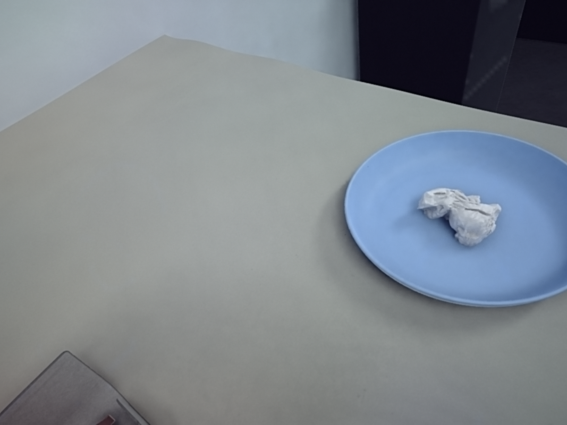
is point (x=442, y=352) nearer to camera compared to the blue plate at (x=553, y=227)
Reply YES or NO.
=> YES
Checking: how far is point (x=211, y=195) from my camera right now? Answer in a sentence.
=> I'd estimate 17.0 inches.
How far away does point (x=18, y=122) sit from the point where this was shot? Tell me briefly.
=> Somewhere near 24.9 inches.
farther from camera: point (x=539, y=273) or point (x=134, y=308)? Answer in a sentence.
=> Point (x=134, y=308) is more distant.
Could you check if point (x=299, y=248) is closer to the camera than 6.2 inches? Reply YES or NO.
=> NO
Give the depth of point (x=470, y=338) relative to the camera. Answer in a sentence.
=> It's roughly 11.0 inches from the lens.
Tell me how far it is between point (x=299, y=248) and the blue plate at (x=553, y=227). Answer in a sentence.
=> The distance is about 8.3 inches.
